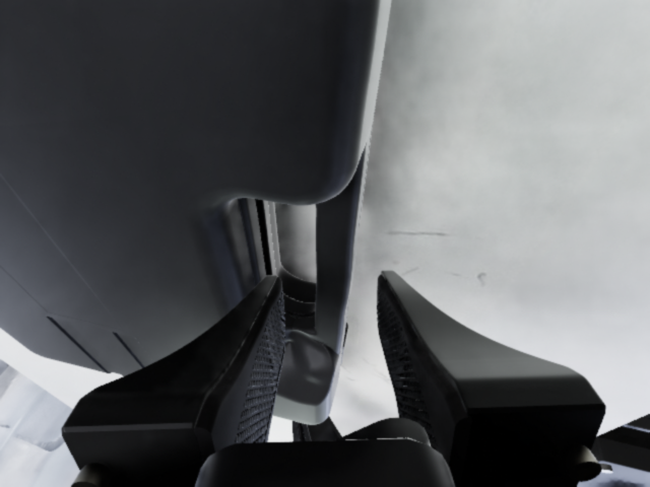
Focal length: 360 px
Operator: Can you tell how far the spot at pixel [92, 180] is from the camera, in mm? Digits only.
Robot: 100
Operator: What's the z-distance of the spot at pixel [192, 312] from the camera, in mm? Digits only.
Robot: 147
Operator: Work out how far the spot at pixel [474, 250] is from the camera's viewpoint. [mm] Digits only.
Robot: 164
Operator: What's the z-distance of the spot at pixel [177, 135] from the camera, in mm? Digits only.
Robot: 82
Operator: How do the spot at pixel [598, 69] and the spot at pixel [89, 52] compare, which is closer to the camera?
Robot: spot at pixel [89, 52]
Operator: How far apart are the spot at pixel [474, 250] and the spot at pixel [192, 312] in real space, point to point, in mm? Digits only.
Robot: 126
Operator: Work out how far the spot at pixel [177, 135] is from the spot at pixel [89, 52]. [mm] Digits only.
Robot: 21
